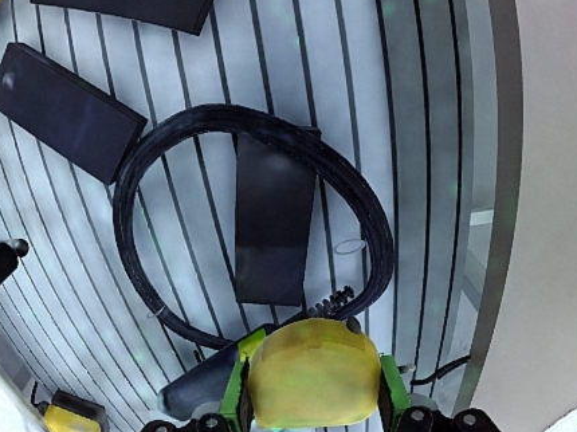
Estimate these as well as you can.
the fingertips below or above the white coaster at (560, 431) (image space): Above.
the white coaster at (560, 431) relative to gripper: Right 233 mm, down 120 mm, forward 26 mm.
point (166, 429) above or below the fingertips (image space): Below.
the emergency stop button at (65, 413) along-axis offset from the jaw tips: 129 mm.
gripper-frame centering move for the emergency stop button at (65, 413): Left 342 mm, down 229 mm.
